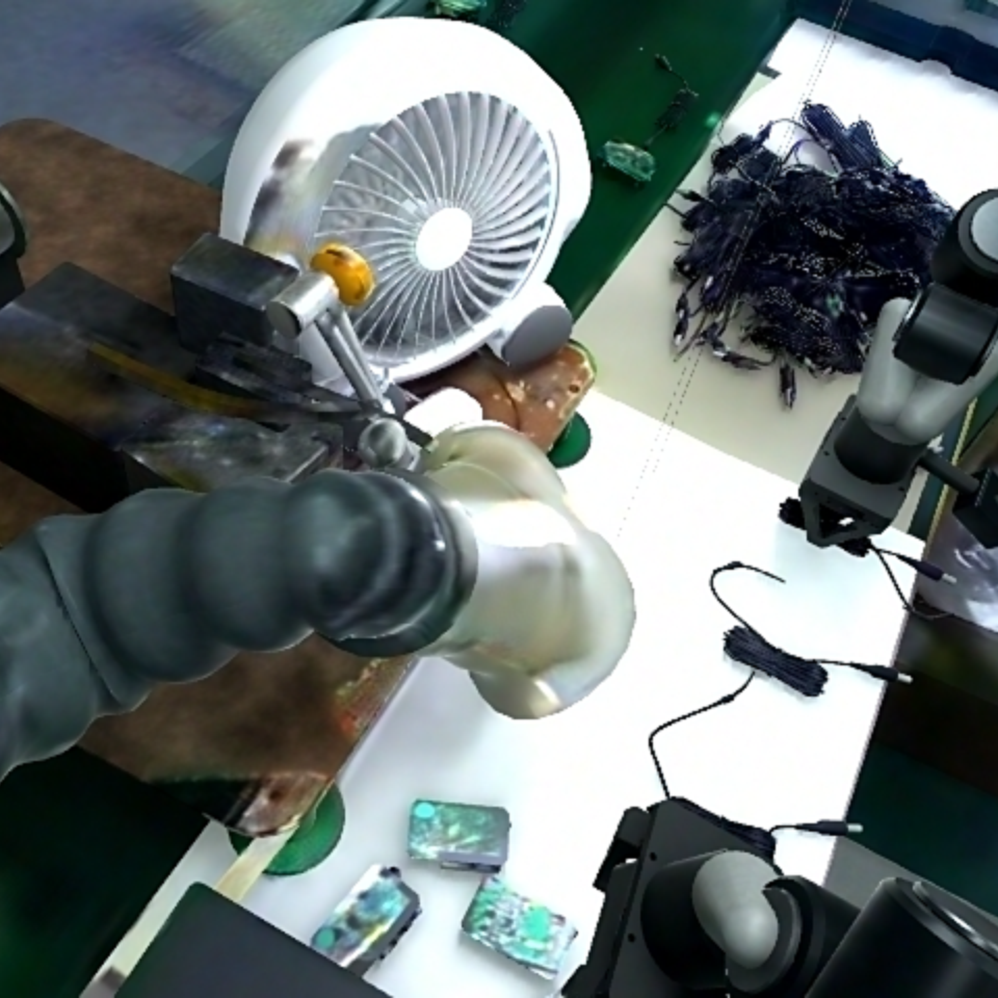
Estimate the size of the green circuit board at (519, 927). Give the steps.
True size ~ 6.5 cm
Endpoints: (472, 901), (566, 954)
Apparent size = sqrt((566 - 472)**2 + (954 - 901)**2) = 108 px
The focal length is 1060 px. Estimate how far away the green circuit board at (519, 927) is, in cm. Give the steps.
Depth = focal length * true size / apparent size = 1060 * 6.5 / 108 = 63.8 cm
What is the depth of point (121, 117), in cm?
111.9
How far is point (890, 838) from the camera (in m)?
1.52
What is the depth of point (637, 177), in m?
1.14
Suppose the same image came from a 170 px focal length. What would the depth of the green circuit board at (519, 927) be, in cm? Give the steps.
Depth = focal length * true size / apparent size = 170 * 6.5 / 108 = 10.2 cm
